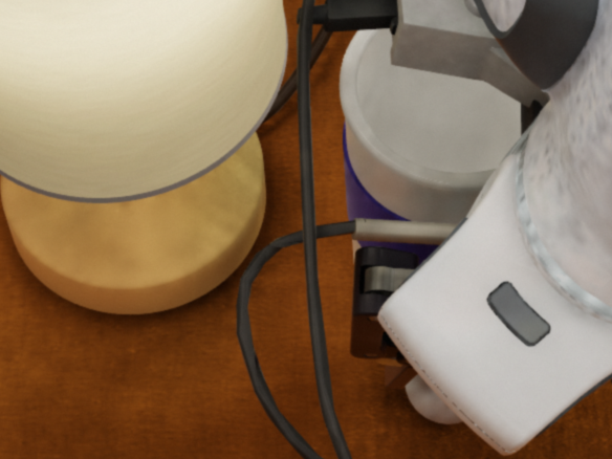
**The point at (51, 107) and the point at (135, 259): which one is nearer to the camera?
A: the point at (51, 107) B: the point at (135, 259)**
A: the point at (51, 107)

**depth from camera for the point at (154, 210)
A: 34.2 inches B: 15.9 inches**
A: 34.2 inches

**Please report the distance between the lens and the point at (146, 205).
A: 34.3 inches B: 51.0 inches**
A: 34.3 inches

